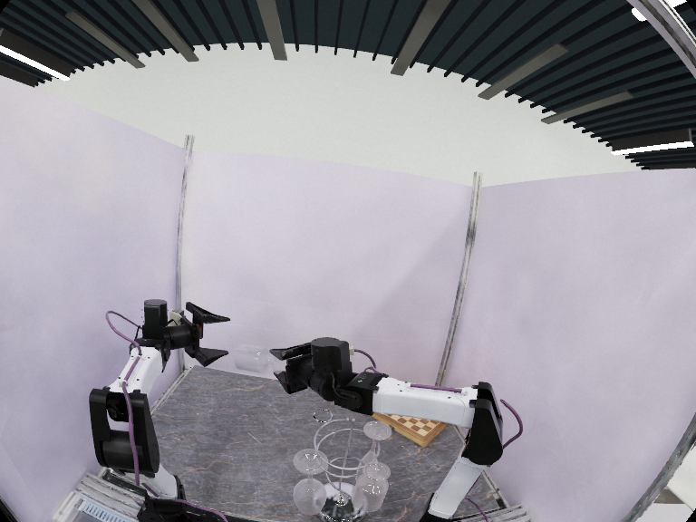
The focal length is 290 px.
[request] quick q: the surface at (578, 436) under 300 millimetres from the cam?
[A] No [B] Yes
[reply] [A] No
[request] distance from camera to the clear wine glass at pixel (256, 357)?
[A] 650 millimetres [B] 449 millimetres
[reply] [A] 650 millimetres
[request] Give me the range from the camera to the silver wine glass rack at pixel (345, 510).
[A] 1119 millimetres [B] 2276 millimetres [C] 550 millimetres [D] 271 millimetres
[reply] [C] 550 millimetres
